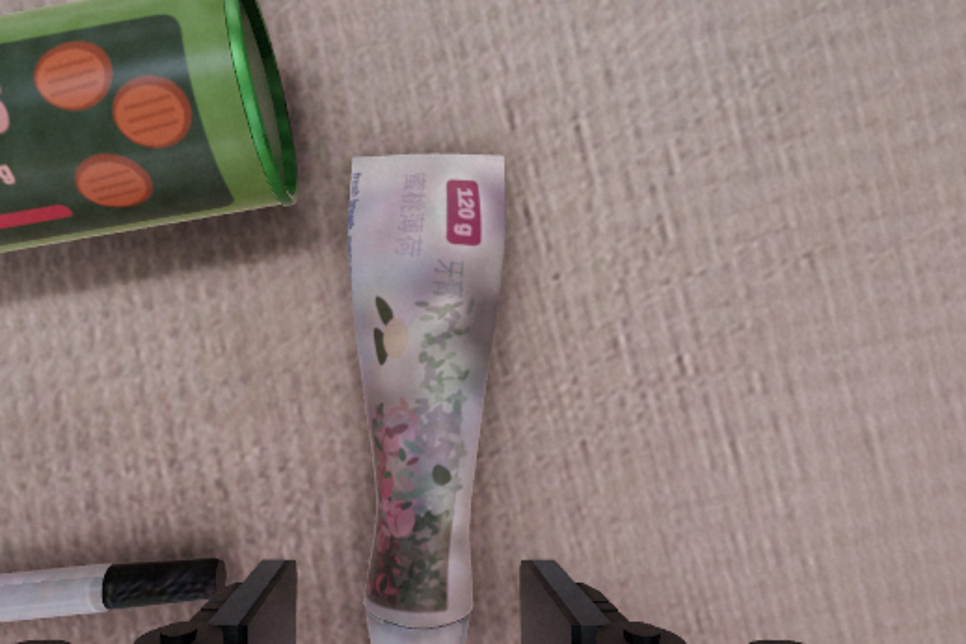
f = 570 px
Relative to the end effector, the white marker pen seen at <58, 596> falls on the left.
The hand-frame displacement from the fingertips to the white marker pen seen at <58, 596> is 11.6 centimetres to the left, 2.2 centimetres down and 7.1 centimetres forward.
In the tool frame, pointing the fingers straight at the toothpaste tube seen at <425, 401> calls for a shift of 0.5 centimetres to the right and 4.3 centimetres up.
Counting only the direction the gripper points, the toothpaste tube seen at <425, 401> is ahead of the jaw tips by 4.9 centimetres.
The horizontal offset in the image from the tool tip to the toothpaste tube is 0.5 centimetres to the right.
